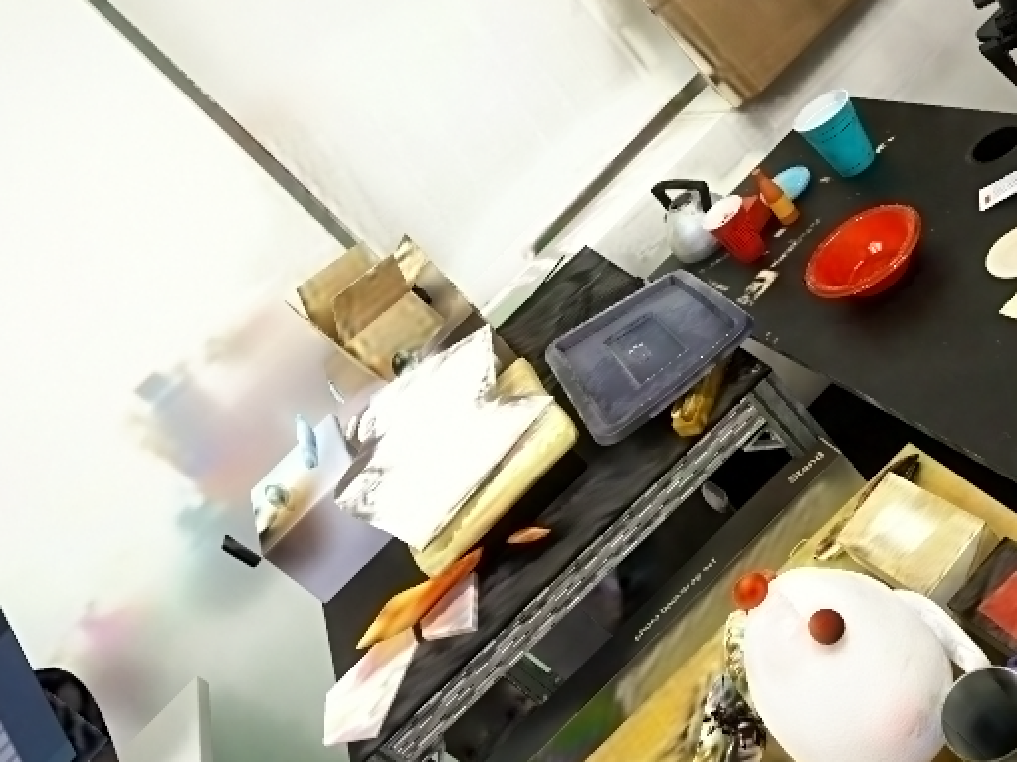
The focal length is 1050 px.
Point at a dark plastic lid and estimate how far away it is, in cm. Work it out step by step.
Location: (637, 373)
Edges: (571, 401), (726, 298)
Span in pixels = sqrt((726 - 571)**2 + (401 - 298)**2) = 186 px
True span ~ 26.1 cm
Distance from the camera = focal length * true span / span in pixels = 1050 * 26.1 / 186 = 147.3 cm
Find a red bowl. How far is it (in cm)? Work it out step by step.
Location: (868, 253)
Edges: (807, 284), (921, 227)
Span in pixels = sqrt((921 - 807)**2 + (284 - 227)**2) = 127 px
True span ~ 17.3 cm
Distance from the camera = focal length * true span / span in pixels = 1050 * 17.3 / 127 = 143.0 cm
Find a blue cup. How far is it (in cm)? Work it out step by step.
Location: (814, 122)
Edges: (811, 101), (871, 162)
Span in pixels = sqrt((871 - 811)**2 + (162 - 101)**2) = 86 px
True span ~ 14.1 cm
Distance from the camera = focal length * true span / span in pixels = 1050 * 14.1 / 86 = 172.2 cm
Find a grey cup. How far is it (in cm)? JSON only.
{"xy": [1002, 741], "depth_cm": 85.5}
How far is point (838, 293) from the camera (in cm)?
143.9
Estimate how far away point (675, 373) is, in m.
1.420
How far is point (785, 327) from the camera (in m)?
1.557
